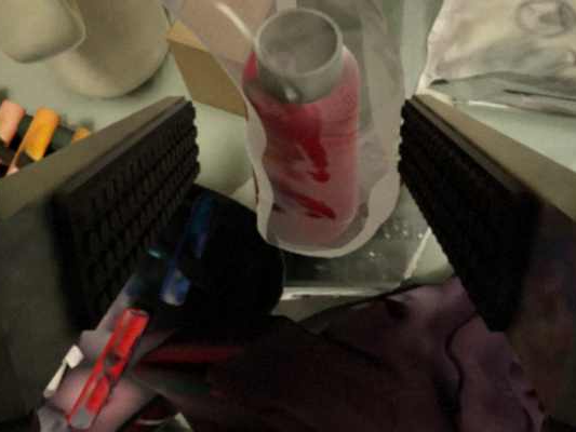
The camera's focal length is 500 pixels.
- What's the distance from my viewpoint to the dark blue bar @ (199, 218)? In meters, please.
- 0.225 m.
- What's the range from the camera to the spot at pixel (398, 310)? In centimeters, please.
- 23.8 cm.
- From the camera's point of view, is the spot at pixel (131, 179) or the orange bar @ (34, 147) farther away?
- The orange bar @ (34, 147).
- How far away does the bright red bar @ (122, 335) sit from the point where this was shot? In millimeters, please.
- 231 mm.
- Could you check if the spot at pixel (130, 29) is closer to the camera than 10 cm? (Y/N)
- N.
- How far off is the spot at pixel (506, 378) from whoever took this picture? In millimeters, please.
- 202 mm.
